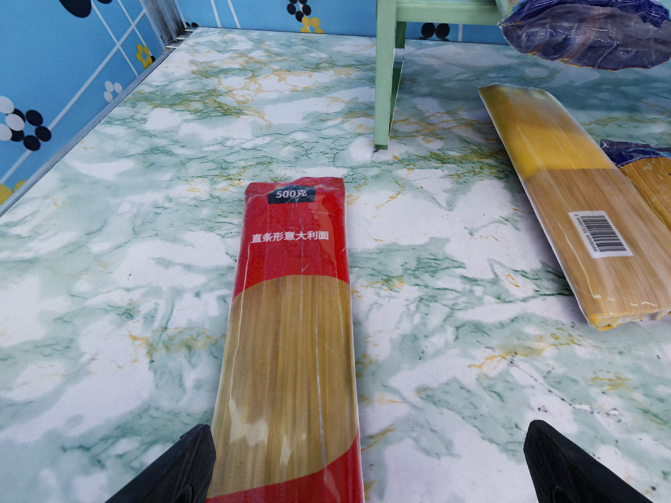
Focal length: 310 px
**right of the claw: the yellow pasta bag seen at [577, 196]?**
Yep

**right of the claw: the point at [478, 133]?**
Yep

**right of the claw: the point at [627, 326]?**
Yep

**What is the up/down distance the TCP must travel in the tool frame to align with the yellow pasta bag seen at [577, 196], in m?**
Up 0.038 m

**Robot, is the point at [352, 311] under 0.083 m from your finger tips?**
Nope

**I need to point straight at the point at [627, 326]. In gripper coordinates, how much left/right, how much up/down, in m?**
Right 0.179 m, down 0.040 m

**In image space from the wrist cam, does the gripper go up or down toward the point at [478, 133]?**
Up

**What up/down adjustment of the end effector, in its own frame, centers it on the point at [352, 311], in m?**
Down 0.037 m

